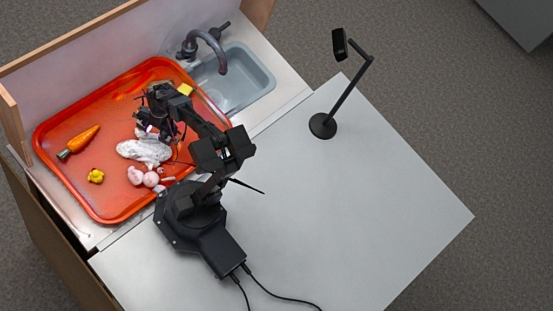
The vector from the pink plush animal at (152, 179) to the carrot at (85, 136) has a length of 0.18 meters.
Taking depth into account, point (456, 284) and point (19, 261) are 1.62 meters apart.
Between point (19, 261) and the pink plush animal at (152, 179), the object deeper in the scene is point (19, 261).
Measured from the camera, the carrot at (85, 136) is 1.30 meters away.
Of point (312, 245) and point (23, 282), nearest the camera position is point (312, 245).
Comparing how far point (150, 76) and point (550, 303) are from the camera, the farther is point (550, 303).
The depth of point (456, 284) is 2.25 meters.
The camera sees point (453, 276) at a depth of 2.27 meters.
